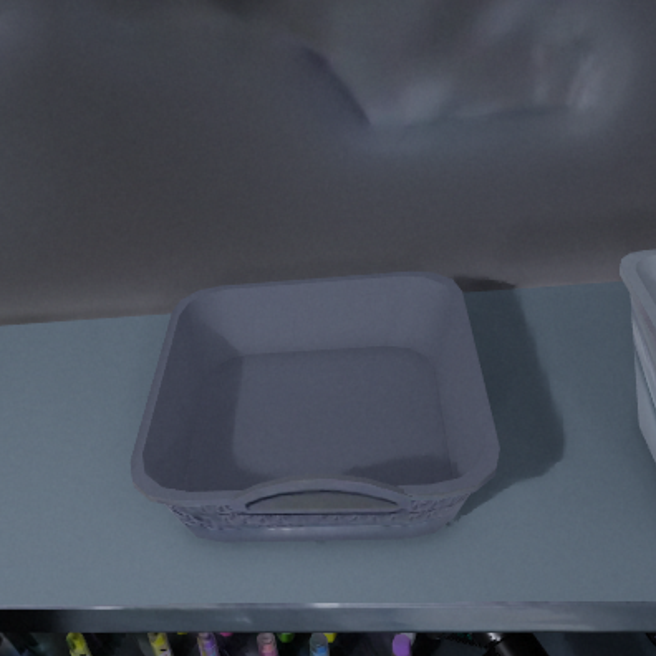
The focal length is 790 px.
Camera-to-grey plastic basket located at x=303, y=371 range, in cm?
71.7cm
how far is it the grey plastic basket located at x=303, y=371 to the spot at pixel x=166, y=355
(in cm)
13.4cm
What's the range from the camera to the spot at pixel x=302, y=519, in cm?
52.6cm
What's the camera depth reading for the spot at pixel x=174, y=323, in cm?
68.4cm
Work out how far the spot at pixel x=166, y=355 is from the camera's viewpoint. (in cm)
64.3cm
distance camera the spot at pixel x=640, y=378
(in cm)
60.5cm
